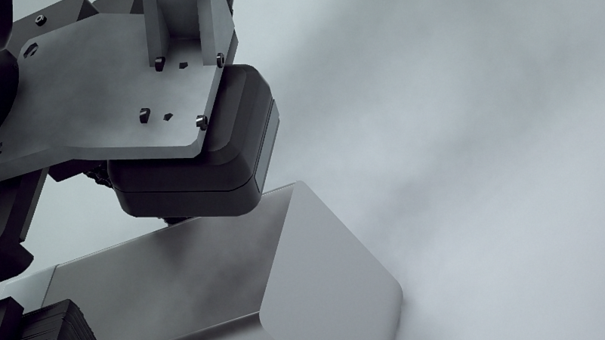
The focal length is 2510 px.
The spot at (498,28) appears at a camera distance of 87.3 cm.
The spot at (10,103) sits 72.3 cm from the camera.
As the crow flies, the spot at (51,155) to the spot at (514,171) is 18.1 cm.
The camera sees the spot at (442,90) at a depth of 86.9 cm.
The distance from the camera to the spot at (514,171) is 81.2 cm.
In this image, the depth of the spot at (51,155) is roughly 69.5 cm.
